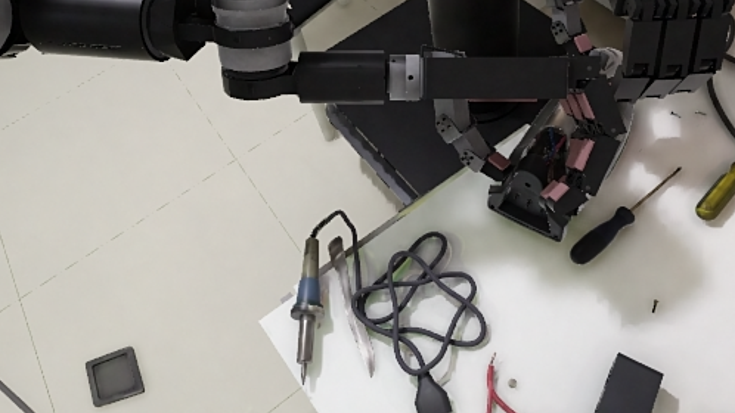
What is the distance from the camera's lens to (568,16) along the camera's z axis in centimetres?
67.6

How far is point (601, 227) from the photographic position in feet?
2.236

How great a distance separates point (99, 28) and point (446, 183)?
0.457 meters

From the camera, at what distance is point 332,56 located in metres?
0.550

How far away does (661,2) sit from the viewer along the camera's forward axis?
0.553m

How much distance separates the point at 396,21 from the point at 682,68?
36.64 inches

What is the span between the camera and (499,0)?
0.968 metres

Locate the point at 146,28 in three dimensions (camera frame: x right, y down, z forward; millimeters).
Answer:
(-203, -167, 536)

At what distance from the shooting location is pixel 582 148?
0.552m

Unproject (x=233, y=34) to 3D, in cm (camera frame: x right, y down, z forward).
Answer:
(-11.8, -15.4, 51.1)

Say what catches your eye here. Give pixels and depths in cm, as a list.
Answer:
- black tangled cord (433, 398): 63.0 cm

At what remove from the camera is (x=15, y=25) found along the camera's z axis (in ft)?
1.904

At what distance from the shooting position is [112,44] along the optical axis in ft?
1.789

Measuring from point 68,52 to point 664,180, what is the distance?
0.680 metres
